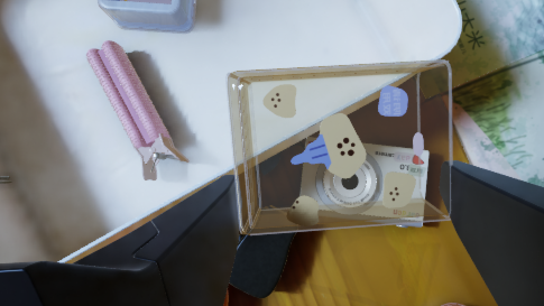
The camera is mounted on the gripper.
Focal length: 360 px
Measured from the camera, the clear case at pixel [293, 122] is 0.099 m away.
The pink hair roller clip at pixel [159, 145] has a depth from the camera of 0.264 m.
Seen from the camera, point [463, 70] lies at a depth of 0.278 m.
Along the camera's viewing axis, point [71, 94] is 0.297 m out.
The estimated depth of point [153, 231] from the camera is 0.072 m.
